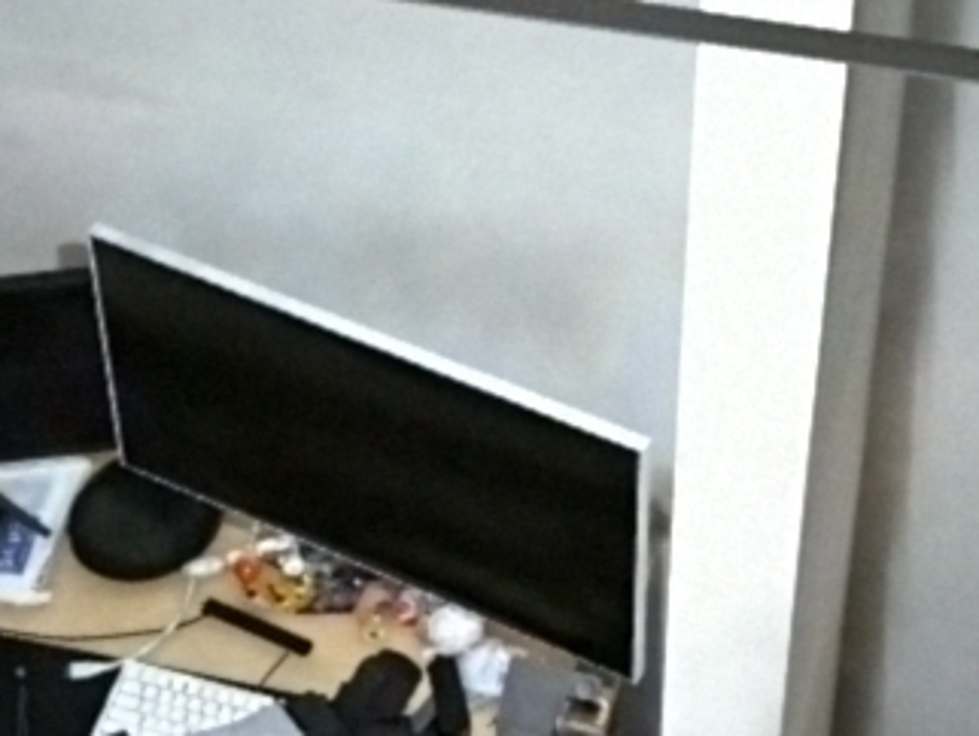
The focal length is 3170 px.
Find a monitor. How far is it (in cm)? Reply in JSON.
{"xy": [369, 494], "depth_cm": 367.3}
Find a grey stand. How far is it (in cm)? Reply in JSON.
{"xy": [521, 691], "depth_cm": 366.7}
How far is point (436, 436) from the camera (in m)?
3.53
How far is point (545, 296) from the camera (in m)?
3.85
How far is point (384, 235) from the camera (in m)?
3.84
